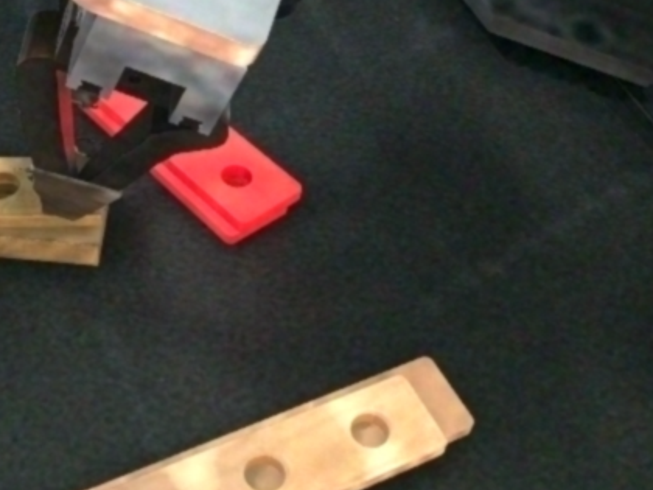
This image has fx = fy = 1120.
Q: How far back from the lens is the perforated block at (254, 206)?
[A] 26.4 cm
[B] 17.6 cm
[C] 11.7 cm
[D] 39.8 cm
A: [D] 39.8 cm
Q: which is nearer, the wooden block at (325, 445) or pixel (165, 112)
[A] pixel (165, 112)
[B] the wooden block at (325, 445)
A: [A] pixel (165, 112)
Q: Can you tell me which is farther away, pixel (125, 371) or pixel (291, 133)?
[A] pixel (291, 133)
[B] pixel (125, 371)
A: [A] pixel (291, 133)
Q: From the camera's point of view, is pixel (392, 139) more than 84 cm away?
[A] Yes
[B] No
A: [B] No
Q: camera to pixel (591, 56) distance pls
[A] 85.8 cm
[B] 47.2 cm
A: [B] 47.2 cm
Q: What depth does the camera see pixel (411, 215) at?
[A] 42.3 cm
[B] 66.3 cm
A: [A] 42.3 cm
